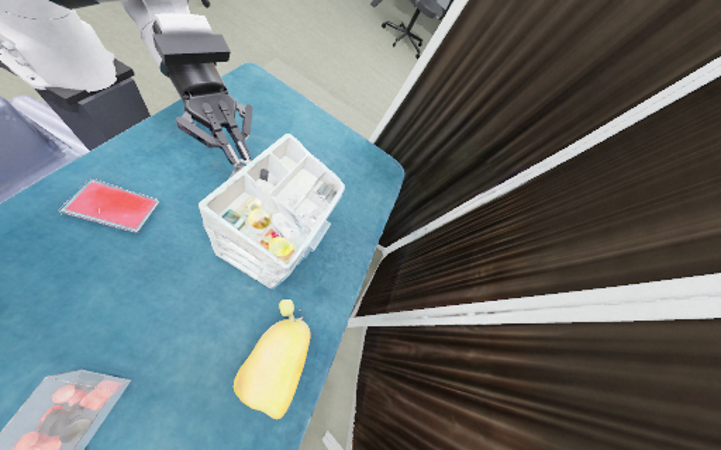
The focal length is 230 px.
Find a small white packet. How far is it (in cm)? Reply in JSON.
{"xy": [283, 224], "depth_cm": 39.1}
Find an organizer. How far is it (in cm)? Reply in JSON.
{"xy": [307, 177], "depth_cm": 48.1}
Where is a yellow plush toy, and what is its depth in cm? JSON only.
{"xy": [276, 390], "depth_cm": 38.8}
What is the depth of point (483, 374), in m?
0.494
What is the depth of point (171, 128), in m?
0.594
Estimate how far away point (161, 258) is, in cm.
47.6
